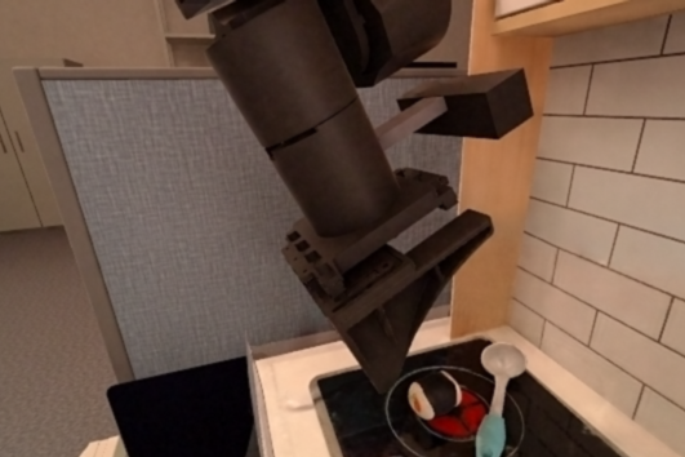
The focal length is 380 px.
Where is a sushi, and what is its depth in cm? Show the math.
Position in the image: (437, 399)
Opposite edges: (411, 406), (457, 383)
Size in the image = sqrt((457 - 411)**2 + (406 - 383)**2) = 51 px
Physical size ~ 4.1 cm
Distance from the camera = focal length * physical size / size in the image = 380 * 4.1 / 51 = 30.5 cm
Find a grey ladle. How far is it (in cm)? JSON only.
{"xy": [494, 360], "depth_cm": 35.6}
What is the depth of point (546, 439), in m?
0.28
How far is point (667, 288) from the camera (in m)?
0.26
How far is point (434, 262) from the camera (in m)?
0.19
